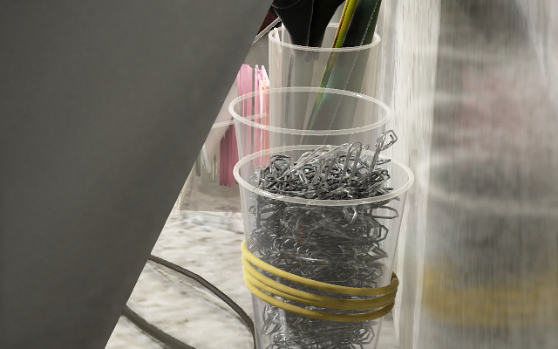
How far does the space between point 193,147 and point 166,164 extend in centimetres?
4.5

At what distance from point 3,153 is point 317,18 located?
0.48 metres

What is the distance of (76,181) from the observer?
11.82 inches

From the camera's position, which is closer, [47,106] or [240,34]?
[47,106]

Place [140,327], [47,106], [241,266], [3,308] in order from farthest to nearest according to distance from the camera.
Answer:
[241,266]
[140,327]
[3,308]
[47,106]

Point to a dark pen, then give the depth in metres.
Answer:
(364,11), 0.690 metres

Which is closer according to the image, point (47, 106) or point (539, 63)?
point (47, 106)

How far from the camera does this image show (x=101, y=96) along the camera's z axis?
0.28m

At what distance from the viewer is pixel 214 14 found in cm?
36.8

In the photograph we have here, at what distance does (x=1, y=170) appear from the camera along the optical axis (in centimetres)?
23.1

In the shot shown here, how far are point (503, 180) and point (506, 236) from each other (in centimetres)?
1.4

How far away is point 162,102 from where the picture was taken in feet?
1.18

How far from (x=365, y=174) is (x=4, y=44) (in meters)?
0.34

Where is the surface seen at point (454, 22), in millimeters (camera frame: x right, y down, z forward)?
(52, -45, 436)

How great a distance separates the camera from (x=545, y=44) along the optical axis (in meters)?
0.28

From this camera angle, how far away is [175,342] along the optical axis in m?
0.59

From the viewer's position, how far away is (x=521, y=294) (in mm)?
301

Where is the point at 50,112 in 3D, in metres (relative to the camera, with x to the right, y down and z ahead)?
(-0.038, -0.010, 0.244)

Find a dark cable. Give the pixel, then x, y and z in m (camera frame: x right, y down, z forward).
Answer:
(229, 302), at (-0.021, 0.055, 0.635)
